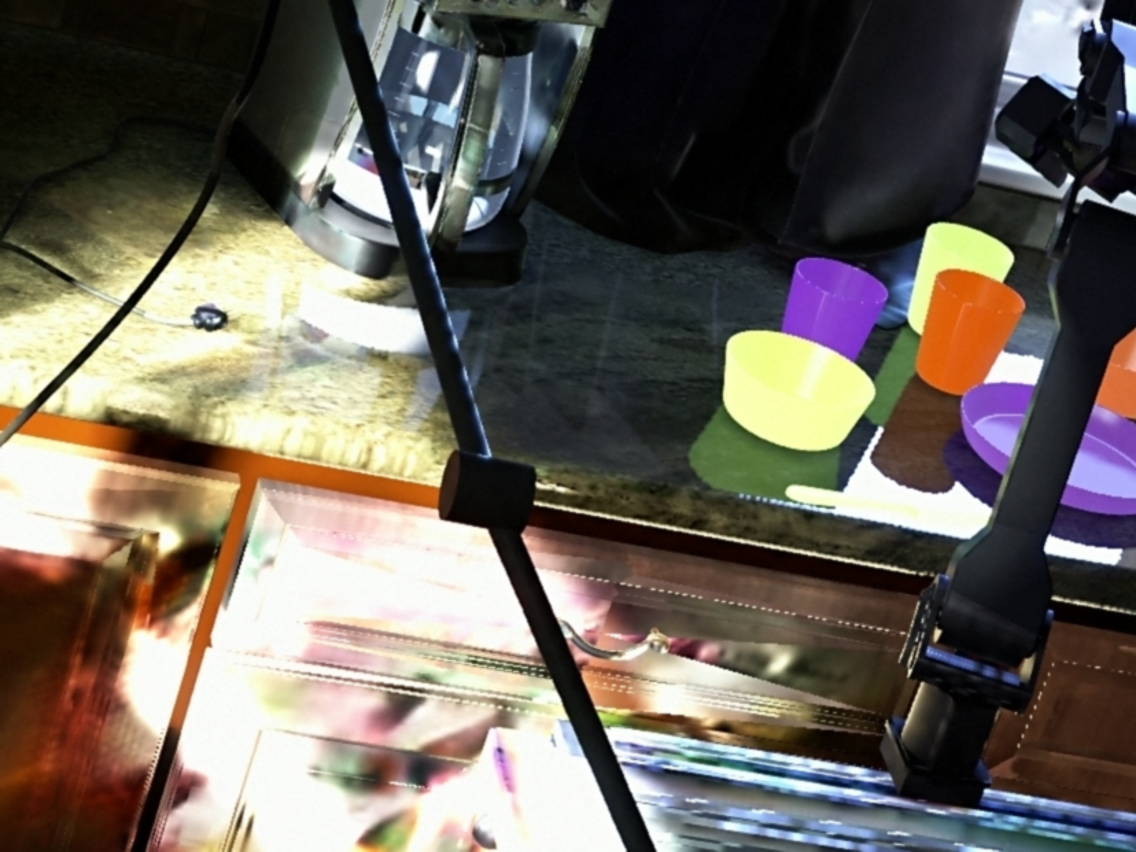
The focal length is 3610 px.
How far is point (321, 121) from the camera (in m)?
2.780
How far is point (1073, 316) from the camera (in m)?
2.435
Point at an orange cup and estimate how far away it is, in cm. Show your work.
Pixel: (956, 343)
Edges: (954, 393), (984, 275)
Span in pixels = √((984 - 954)² + (393 - 275)²) = 122 px
Real span ≈ 10.4 cm
Distance = focal length × real span / span in pixels = 3610 × 10.4 / 122 = 307.7 cm
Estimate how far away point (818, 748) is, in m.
2.796
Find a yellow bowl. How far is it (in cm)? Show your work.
Pixel: (773, 369)
Edges: (725, 369), (861, 415)
Span in pixels = √((861 - 725)² + (415 - 369)²) = 144 px
Real span ≈ 10.9 cm
Distance = focal length × real span / span in pixels = 3610 × 10.9 / 144 = 273.3 cm
